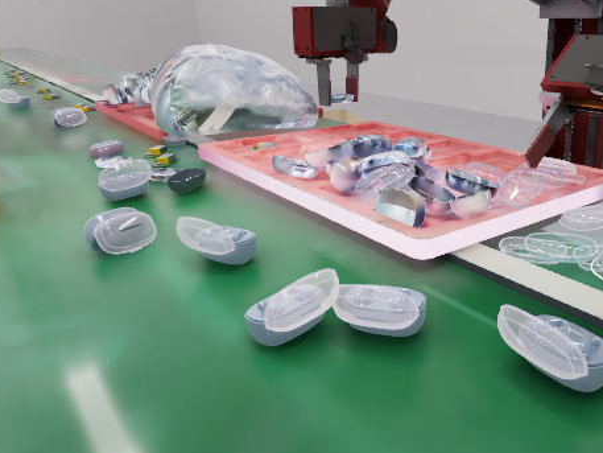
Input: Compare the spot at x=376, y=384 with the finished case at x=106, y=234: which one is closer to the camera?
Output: The spot at x=376, y=384.
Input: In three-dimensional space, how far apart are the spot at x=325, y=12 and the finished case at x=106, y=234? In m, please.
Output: 0.498 metres.
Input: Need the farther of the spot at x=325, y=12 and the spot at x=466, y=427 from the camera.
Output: The spot at x=325, y=12.
